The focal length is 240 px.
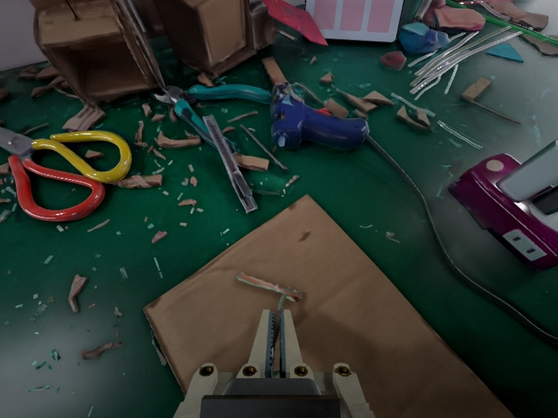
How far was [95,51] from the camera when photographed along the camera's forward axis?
331 mm

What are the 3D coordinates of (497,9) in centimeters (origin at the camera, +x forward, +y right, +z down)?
(48.6, 44.4, -40.7)

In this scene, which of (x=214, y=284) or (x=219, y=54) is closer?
(x=214, y=284)

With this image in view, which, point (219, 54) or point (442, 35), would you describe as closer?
point (219, 54)

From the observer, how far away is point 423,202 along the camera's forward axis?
245 millimetres

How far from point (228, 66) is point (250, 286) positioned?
13.17 inches

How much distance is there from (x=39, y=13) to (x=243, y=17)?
233mm

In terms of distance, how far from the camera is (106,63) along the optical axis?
1.131ft

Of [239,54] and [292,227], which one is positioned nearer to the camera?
[292,227]

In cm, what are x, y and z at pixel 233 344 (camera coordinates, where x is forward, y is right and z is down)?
(18.2, -3.5, 10.3)

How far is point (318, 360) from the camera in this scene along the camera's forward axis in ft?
0.580

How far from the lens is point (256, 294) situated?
20.0 cm

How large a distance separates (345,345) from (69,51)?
0.469 m

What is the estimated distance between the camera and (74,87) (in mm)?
292

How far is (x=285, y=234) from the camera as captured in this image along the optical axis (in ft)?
0.742

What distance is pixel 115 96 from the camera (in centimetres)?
33.0

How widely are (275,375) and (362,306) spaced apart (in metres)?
0.085
